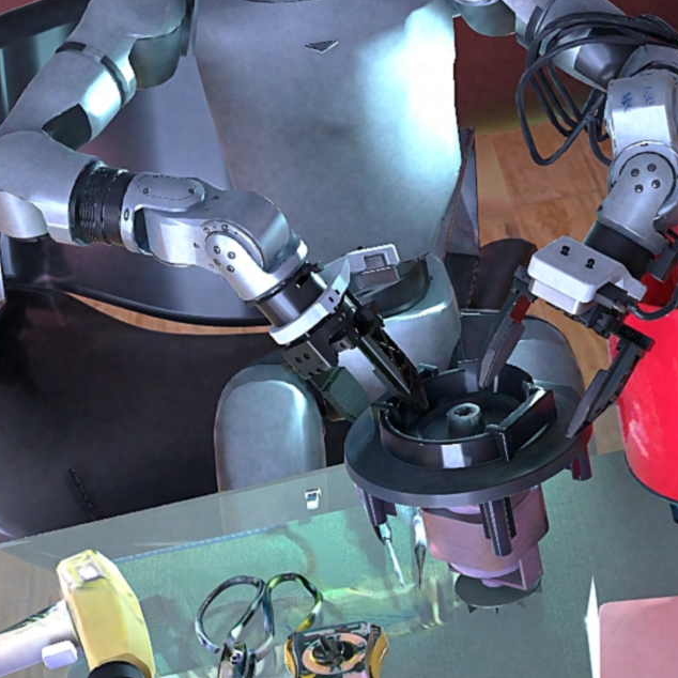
The black round motor housing at (502,464) lies at a distance from the metal scissors at (231,665) of about 0.26 meters.
The depth of the yellow-green cordless drill at (97,613) is 1.88 meters.
From the look of it, the black round motor housing at (502,464) is 1.78 meters from the camera.
The distance between the lens and the metal scissors at (231,665) is 1.87 meters.
From the viewpoint of this photo, the point at (338,321) is 1.83 meters away.
The distance separating the point at (131,357) and the yellow-green cordless drill at (97,613) is roughly 1.17 meters.
